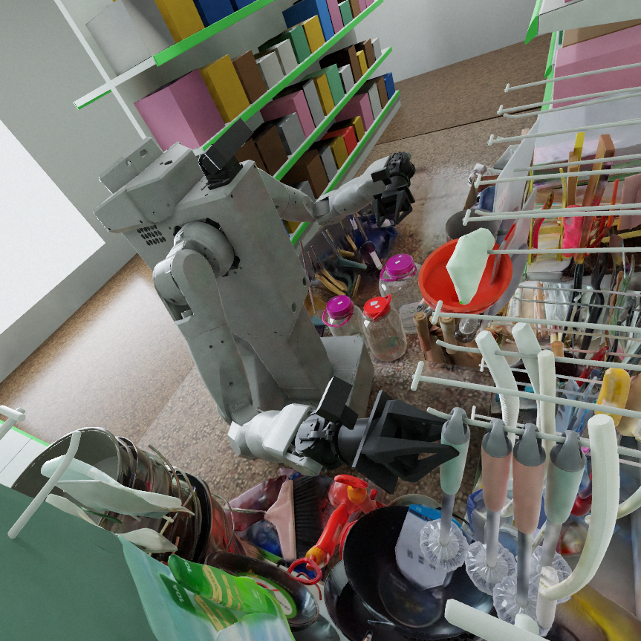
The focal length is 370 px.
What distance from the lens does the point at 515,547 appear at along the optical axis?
88.3 centimetres

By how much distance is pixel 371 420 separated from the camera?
428mm

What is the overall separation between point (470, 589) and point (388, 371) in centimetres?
96.3

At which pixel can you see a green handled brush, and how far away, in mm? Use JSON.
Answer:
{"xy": [452, 552], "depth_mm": 673}

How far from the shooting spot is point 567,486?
13.26 inches

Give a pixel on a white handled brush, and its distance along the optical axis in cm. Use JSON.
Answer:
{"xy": [500, 367], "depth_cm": 37.9}

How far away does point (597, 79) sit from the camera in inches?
43.65

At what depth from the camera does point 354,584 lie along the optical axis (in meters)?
0.78

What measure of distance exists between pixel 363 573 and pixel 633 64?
1.09 metres

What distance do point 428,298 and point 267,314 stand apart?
26.26 inches

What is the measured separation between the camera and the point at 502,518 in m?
0.61

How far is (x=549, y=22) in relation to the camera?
29.35 inches

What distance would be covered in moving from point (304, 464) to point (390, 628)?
1.459 feet

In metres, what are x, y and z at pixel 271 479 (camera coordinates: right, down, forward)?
(-0.193, 0.616, 1.376)

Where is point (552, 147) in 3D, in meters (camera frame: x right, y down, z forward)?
(0.549, -0.408, 0.933)

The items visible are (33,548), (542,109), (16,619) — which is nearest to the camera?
(16,619)

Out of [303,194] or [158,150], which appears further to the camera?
[303,194]

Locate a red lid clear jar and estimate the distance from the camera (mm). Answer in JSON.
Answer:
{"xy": [386, 327], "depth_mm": 1605}

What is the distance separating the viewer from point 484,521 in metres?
0.57

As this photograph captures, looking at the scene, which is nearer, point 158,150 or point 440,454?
point 440,454
